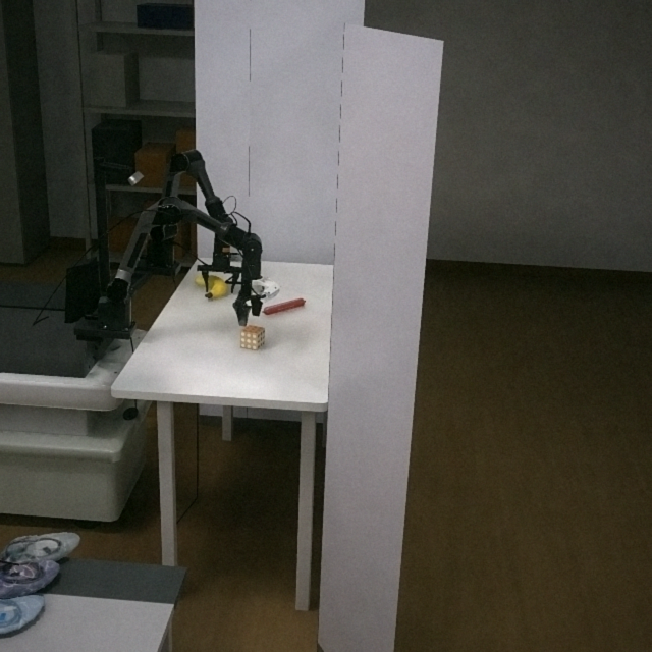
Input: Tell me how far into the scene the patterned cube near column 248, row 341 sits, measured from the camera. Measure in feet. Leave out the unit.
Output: 9.2
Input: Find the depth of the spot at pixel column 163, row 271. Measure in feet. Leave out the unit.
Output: 10.9
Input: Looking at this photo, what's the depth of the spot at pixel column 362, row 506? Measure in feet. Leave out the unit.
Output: 7.5
